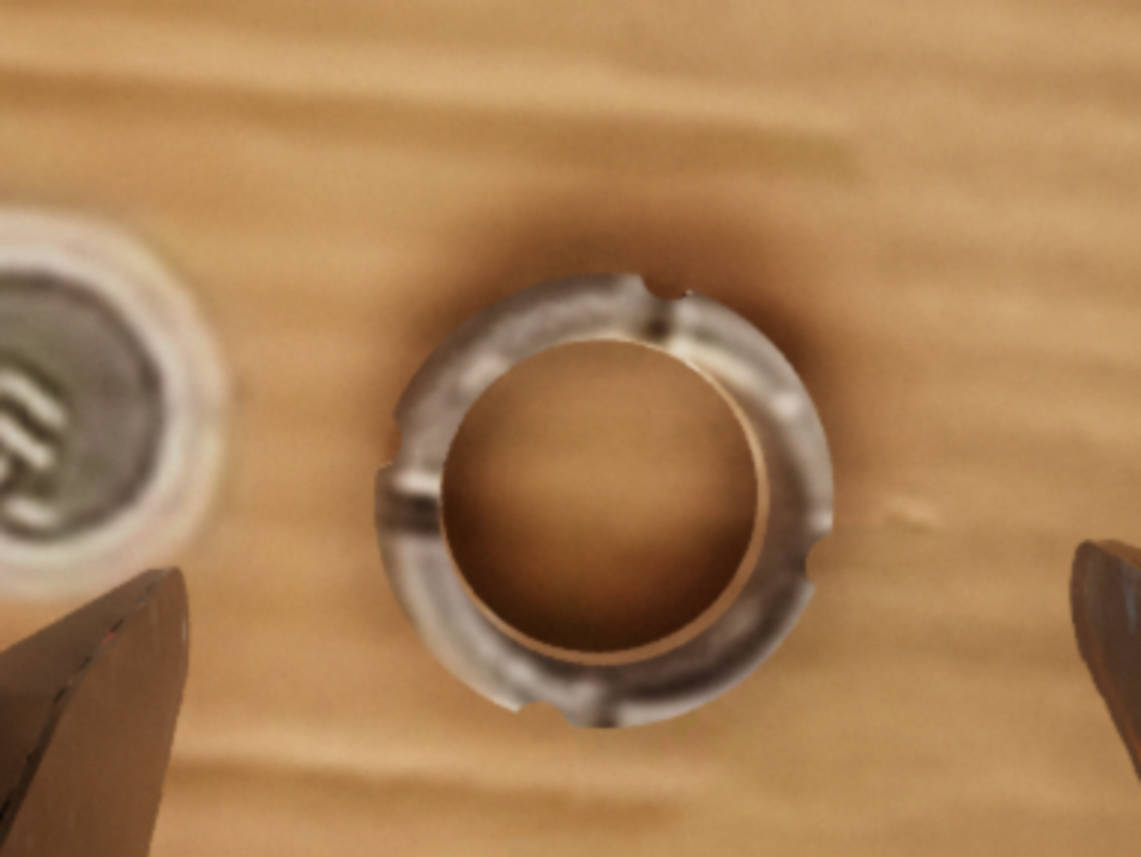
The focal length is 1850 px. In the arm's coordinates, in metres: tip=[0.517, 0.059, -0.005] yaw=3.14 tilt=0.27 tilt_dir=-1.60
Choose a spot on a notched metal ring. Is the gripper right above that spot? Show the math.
Notched metal ring: pixel (537, 319)
Going straight down, the gripper lands at: (600, 531)
Offset right in the image ≈ -0.005 m
Offset up in the image ≈ 0.018 m
Image right, in the arm's axes = (cos(yaw), sin(yaw)) = (cos(3.14), sin(3.14)) = (-1.000, 0.002)
Image up, in the arm's axes = (-sin(yaw), cos(yaw)) = (-0.002, -1.000)
Move = offset right * image right + offset up * image up = -0.005 * (-1.000, 0.002) + 0.018 * (-0.002, -1.000) = (0.005, -0.018) m
Goal = tip + move = (0.517, 0.059) + (0.005, -0.018) = (0.522, 0.041) m
Length of the move = sqrt(0.005^2 + (-0.018)^2) = 0.019 m
Lined up (within 0.02 m)? 0.019 < 0.02, so yes
